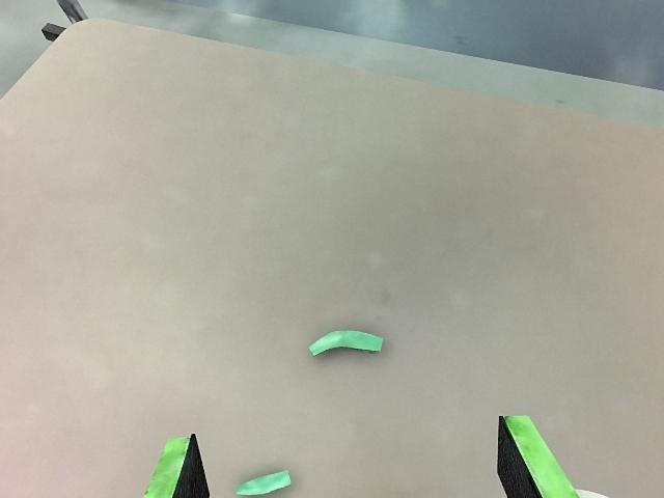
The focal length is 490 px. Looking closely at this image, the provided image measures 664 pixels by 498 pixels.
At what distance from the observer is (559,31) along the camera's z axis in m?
1.64

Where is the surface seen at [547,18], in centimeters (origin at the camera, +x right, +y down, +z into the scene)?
(73.6, -78.9, 167.7)

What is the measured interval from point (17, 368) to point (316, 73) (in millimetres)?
266

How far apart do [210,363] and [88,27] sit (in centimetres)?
30.9

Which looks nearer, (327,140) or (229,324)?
(229,324)

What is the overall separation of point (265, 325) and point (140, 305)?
0.07 m

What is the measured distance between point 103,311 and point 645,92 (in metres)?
1.70

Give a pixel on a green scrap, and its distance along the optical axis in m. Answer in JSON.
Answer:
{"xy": [332, 338], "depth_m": 0.253}

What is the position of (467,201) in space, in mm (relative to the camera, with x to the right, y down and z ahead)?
(82, -29, 296)

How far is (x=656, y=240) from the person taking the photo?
27.7 cm

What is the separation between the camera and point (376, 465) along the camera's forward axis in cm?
22.7

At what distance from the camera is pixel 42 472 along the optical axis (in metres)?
0.23

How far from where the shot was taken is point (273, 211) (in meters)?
0.30

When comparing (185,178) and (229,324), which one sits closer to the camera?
(229,324)

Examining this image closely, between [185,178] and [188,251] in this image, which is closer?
[188,251]

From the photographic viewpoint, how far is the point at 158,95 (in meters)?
0.35

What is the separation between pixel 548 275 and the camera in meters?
0.27

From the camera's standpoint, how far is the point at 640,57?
5.122ft
